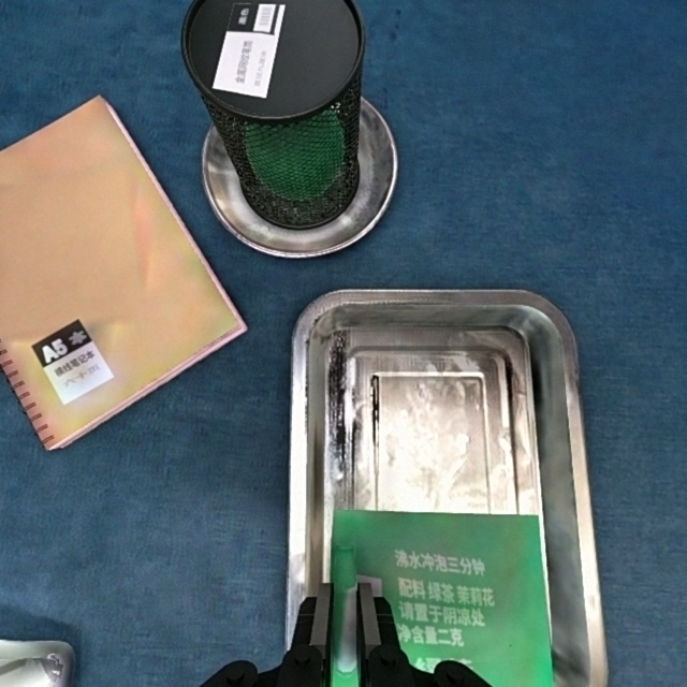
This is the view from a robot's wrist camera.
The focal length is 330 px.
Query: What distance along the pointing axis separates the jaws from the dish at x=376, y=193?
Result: 0.074 metres
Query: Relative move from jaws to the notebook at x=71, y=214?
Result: left 0.189 metres, up 0.211 metres, forward 0.065 metres
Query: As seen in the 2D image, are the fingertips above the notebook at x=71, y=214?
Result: no
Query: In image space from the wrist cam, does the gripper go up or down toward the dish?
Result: up
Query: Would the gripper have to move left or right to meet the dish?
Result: right
